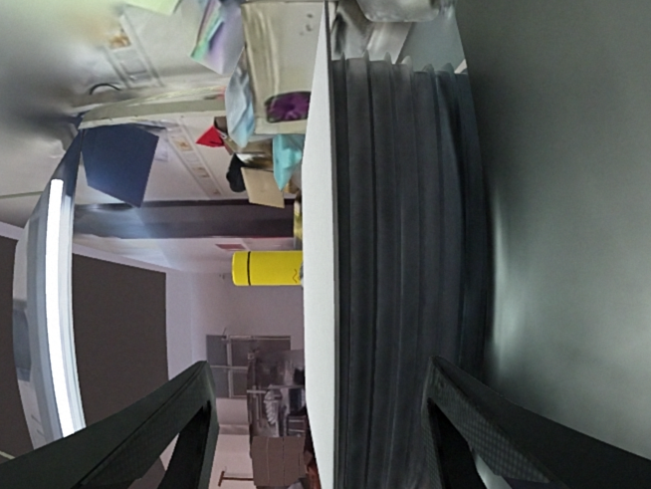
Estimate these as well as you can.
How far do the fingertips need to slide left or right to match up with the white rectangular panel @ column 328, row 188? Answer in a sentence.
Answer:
Measured sideways from the fingers, the position of the white rectangular panel @ column 328, row 188 is 4 millimetres to the right.
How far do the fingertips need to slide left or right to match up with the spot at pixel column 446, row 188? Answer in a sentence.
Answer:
Measured sideways from the fingers, the position of the spot at pixel column 446, row 188 is 51 millimetres to the right.
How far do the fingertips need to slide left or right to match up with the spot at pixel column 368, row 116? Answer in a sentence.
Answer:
Measured sideways from the fingers, the position of the spot at pixel column 368, row 116 is 19 millimetres to the right.
